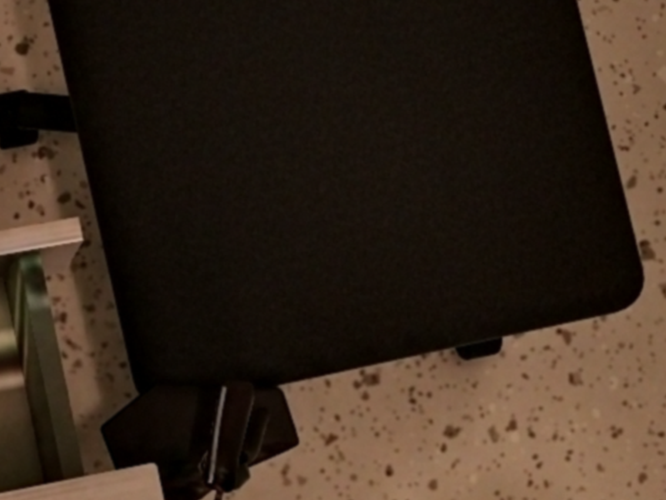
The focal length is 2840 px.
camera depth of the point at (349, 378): 2.9 m
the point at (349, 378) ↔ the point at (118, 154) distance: 0.6 m
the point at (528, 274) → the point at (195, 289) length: 0.3 m
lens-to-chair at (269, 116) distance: 2.4 m
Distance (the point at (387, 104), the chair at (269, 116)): 0.1 m
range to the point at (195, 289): 2.4 m
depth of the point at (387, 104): 2.4 m
